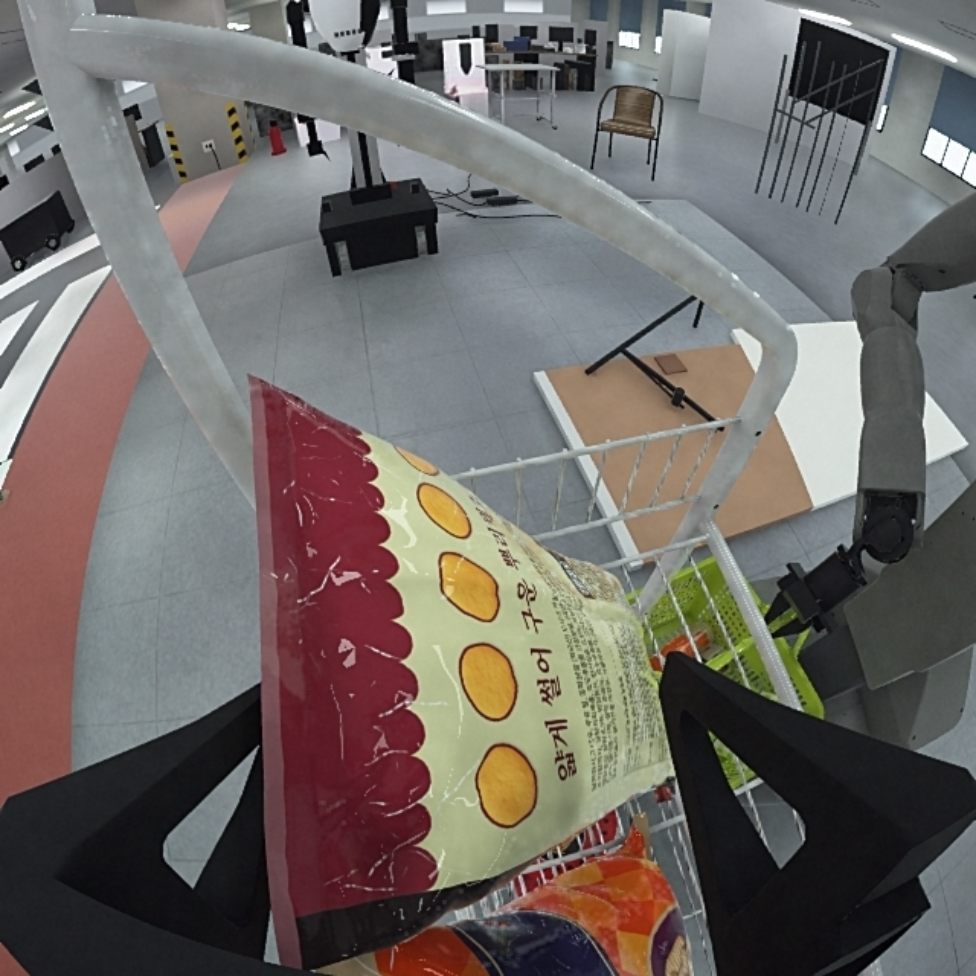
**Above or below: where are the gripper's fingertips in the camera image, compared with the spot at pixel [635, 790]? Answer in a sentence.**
In the camera image, the gripper's fingertips are above the spot at pixel [635, 790].

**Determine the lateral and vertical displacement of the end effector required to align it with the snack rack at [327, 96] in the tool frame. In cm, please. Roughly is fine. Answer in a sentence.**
Pointing the fingers straight at the snack rack at [327, 96] calls for a shift of 3 centimetres left and 14 centimetres up.

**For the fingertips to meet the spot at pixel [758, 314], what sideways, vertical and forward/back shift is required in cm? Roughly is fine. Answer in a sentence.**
Seen from the gripper's frame, the fingertips reach the spot at pixel [758, 314] by moving 12 centimetres right, 9 centimetres up and 10 centimetres forward.

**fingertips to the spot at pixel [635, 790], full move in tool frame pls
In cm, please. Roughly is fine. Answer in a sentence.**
The fingertips will meet the spot at pixel [635, 790] after a gripper-frame move of 6 centimetres right, 8 centimetres down and 2 centimetres forward.

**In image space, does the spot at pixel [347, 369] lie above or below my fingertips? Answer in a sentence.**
In the photo, the spot at pixel [347, 369] is above the fingertips.

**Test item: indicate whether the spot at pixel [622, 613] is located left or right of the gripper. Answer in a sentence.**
With respect to the fingers, the spot at pixel [622, 613] is located on the right.

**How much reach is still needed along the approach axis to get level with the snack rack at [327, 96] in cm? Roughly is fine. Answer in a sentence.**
Projected onto the approach axis, the distance from the fingertips to the snack rack at [327, 96] comes to 3 centimetres.

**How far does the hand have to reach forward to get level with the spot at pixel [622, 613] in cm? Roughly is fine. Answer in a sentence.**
The gripper's remaining advance to be level with the spot at pixel [622, 613] is 7 centimetres.

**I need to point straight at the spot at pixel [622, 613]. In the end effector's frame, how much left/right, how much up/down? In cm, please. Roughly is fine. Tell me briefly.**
The gripper should go 6 centimetres right and 3 centimetres down.

